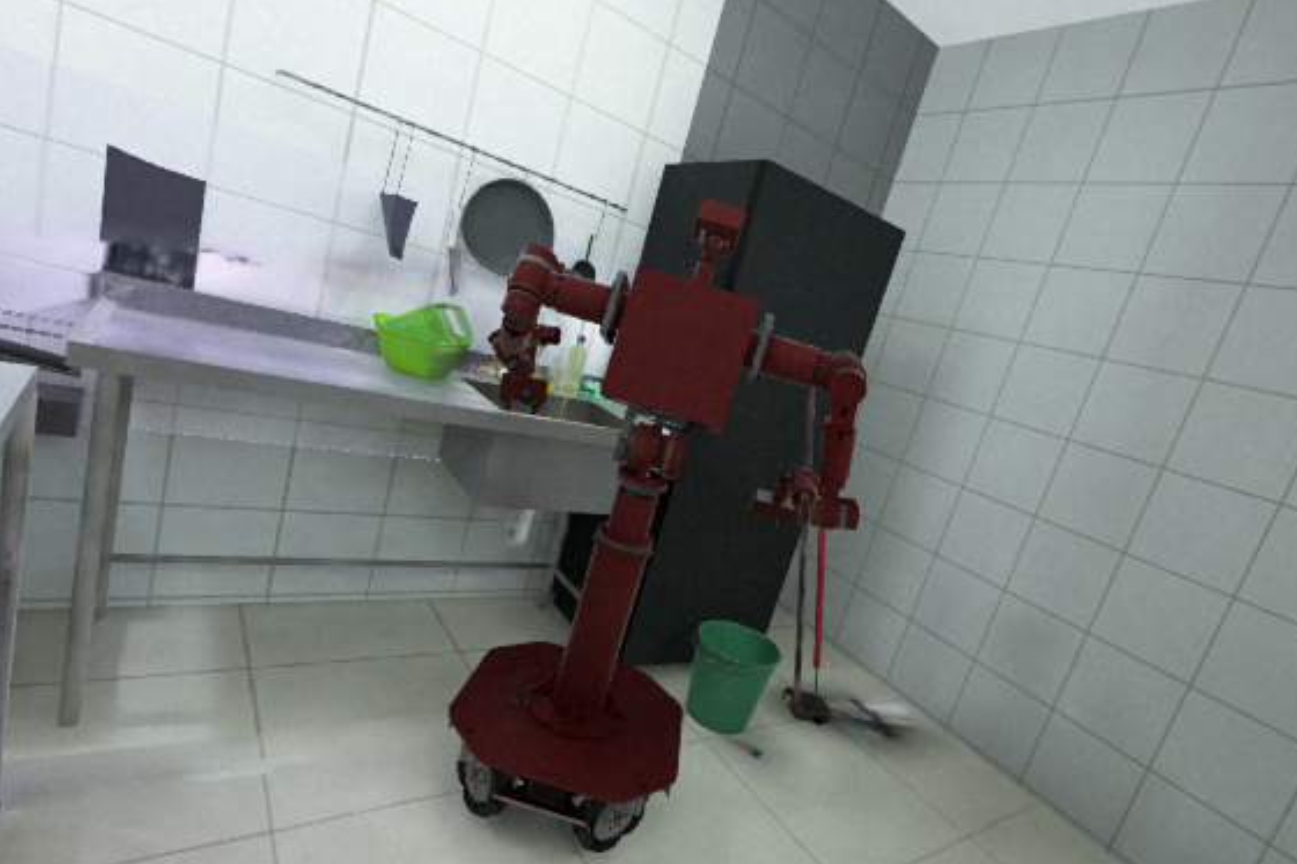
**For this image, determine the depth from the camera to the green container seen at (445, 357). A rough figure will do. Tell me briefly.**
Maybe 1.9 meters.

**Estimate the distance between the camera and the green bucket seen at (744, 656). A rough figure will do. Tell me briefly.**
2.4 meters or so.

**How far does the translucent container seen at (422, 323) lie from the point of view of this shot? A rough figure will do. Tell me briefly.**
Around 1.9 meters.

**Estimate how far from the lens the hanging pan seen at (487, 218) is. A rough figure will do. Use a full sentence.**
The camera is 2.2 meters from the hanging pan seen at (487, 218).

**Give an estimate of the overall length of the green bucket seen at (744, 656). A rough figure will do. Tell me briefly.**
Around 0.4 meters, longest side.

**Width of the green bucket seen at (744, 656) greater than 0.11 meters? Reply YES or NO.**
YES

